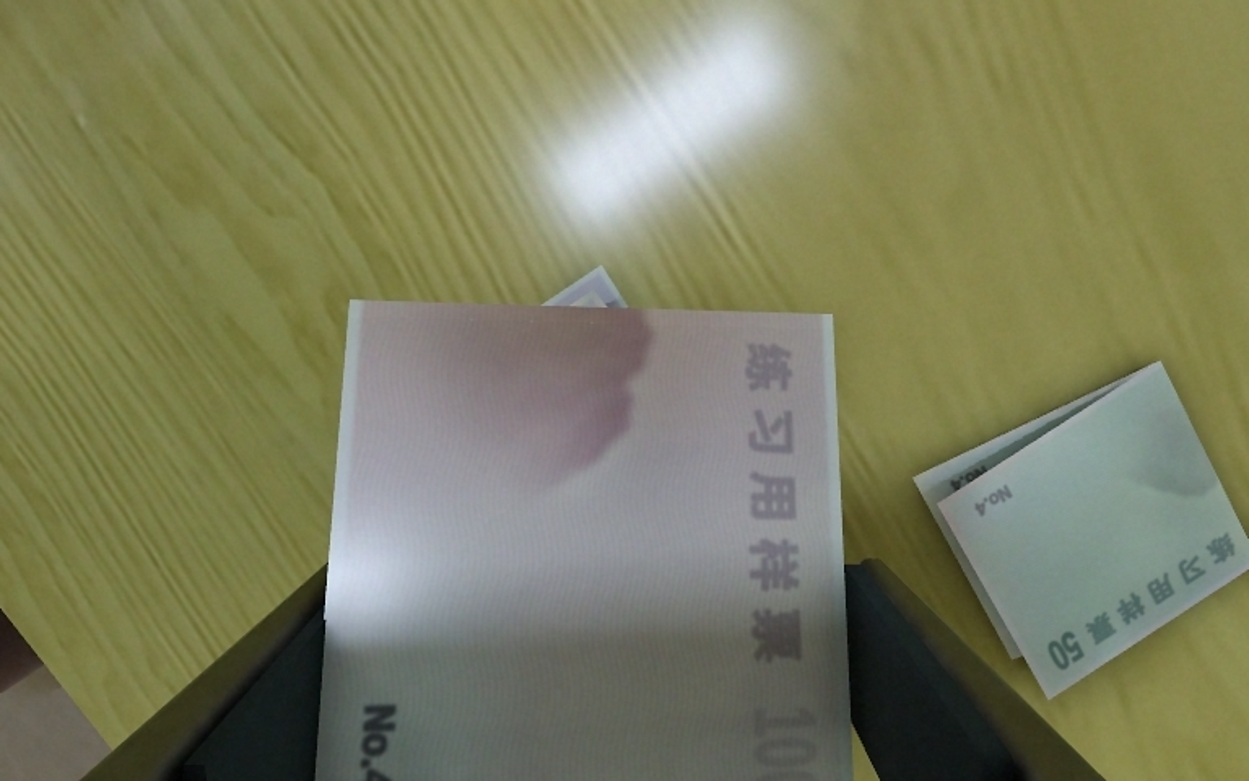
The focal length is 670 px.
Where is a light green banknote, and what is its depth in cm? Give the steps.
Pixel: (1096, 578)
Endpoints: (1036, 418), (1144, 635)
Size in the image = √((1144 − 1036)² + (635 − 418)²) = 242 px
Actual size ≈ 6.9 cm
Distance = focal length × actual size ÷ size in the image = 670 × 6.9 ÷ 242 = 19.1 cm
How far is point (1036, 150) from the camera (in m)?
0.180
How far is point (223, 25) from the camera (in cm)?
20.0
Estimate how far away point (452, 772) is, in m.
0.089
